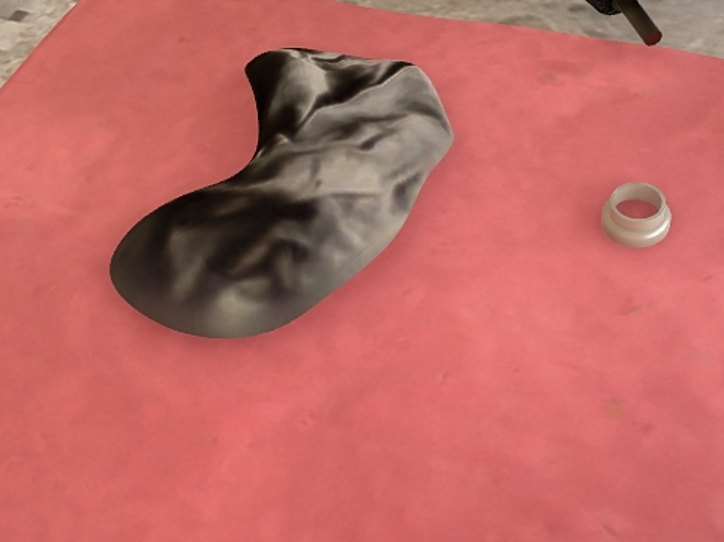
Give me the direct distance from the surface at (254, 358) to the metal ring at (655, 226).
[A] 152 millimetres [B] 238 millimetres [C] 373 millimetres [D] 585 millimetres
[B]
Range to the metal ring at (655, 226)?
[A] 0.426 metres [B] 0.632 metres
[B]
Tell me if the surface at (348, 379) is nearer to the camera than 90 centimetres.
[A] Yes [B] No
[A]
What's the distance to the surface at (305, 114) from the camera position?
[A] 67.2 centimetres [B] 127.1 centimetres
[A]
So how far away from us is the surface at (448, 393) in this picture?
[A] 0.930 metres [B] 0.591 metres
[B]
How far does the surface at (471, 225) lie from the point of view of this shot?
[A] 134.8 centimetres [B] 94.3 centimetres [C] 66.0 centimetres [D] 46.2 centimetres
[C]
